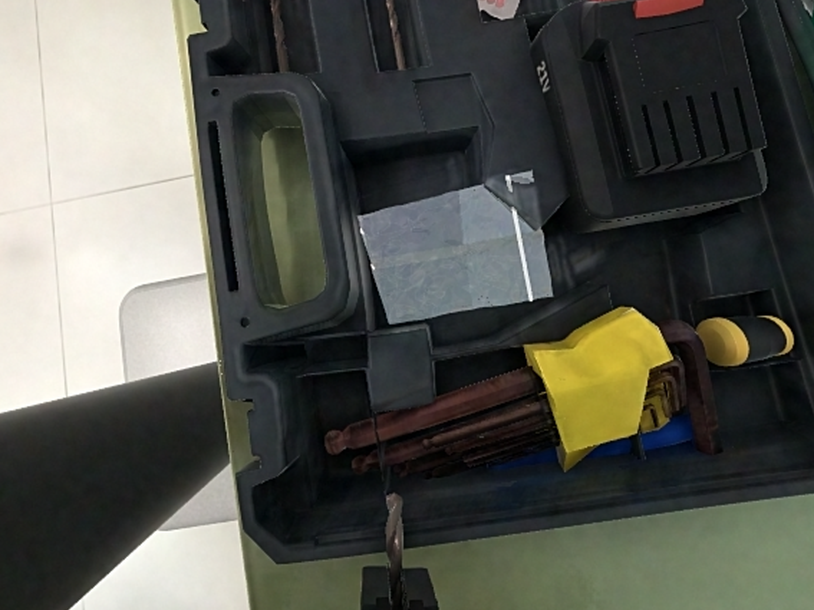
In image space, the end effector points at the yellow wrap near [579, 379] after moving up.
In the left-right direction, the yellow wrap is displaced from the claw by three inches right.
